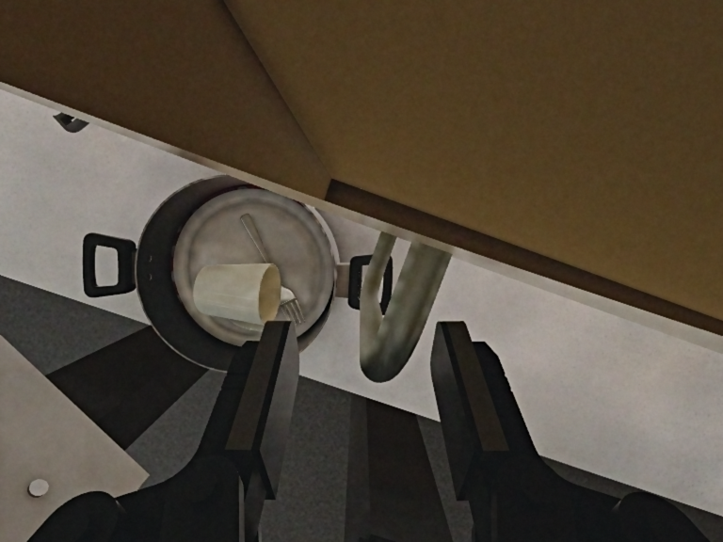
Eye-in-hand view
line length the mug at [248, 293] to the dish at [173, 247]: 16.2 cm
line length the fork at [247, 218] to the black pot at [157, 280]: 14.2 cm
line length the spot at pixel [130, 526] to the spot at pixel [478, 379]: 7.1 cm
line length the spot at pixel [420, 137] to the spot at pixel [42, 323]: 187.2 cm
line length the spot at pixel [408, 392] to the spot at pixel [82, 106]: 58.6 cm
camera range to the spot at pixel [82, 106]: 3.0 cm
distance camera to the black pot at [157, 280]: 48.4 cm
